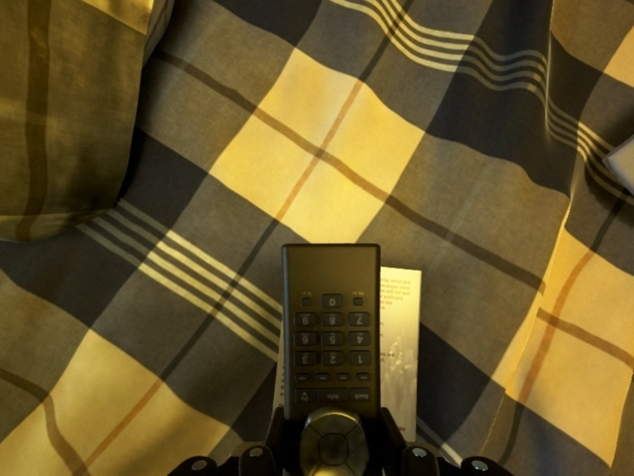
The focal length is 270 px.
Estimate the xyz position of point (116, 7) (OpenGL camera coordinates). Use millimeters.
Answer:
(-130, 150, -178)

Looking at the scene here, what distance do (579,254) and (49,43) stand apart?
428 millimetres

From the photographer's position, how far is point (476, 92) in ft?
0.819

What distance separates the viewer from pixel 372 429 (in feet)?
0.419

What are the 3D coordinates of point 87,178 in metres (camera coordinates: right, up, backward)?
(-0.170, 0.044, -0.202)

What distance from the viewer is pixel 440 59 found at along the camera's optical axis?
0.270 metres

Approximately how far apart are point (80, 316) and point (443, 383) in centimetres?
30.0

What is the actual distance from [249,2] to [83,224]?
0.261 meters

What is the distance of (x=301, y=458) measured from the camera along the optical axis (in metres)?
0.124

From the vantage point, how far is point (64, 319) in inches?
9.03

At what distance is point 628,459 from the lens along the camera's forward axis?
22.8 centimetres

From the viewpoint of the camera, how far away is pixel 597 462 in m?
0.203

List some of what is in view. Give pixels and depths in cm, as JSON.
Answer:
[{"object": "black remote", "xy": [332, 370], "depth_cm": 13.1}]

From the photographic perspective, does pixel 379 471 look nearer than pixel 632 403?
Yes

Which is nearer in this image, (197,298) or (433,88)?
(197,298)

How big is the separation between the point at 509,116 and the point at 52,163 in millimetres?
344

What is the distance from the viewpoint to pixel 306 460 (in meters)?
0.124

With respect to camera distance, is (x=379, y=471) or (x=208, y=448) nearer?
(x=379, y=471)
